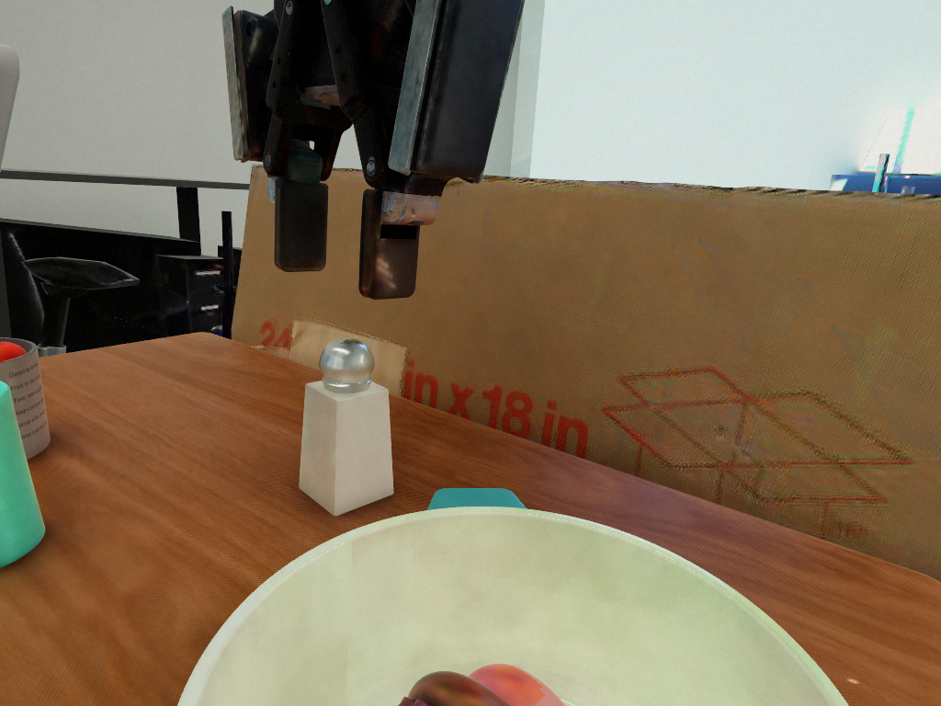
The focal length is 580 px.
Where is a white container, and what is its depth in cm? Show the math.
Pixel: (332, 469)
Endpoints: (345, 338), (345, 512)
Apparent span = 512 − 338 = 174 px
Actual span ≈ 8.2 cm
Depth = focal length × actual span ÷ apparent span = 580 × 8.2 ÷ 174 = 27.3 cm
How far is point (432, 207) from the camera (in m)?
0.20
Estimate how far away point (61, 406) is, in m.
0.37
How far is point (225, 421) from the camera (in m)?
0.37
